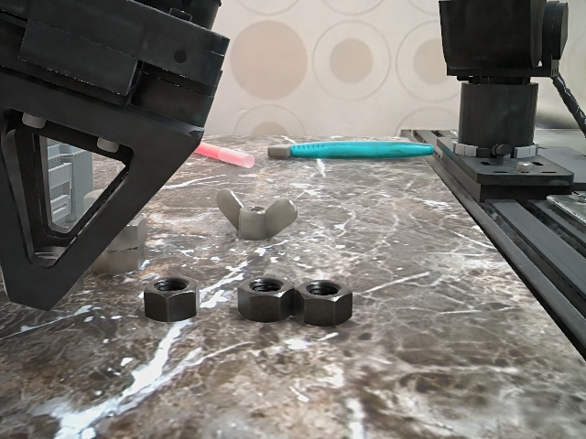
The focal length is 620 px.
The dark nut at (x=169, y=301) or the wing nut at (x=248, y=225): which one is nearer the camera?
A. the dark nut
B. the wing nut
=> A. the dark nut
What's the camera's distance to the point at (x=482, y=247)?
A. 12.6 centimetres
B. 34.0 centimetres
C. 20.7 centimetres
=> B. 34.0 centimetres
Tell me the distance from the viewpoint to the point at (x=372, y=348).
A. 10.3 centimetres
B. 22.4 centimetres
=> B. 22.4 centimetres
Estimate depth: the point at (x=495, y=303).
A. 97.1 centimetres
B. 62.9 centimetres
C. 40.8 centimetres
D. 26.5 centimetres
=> D. 26.5 centimetres
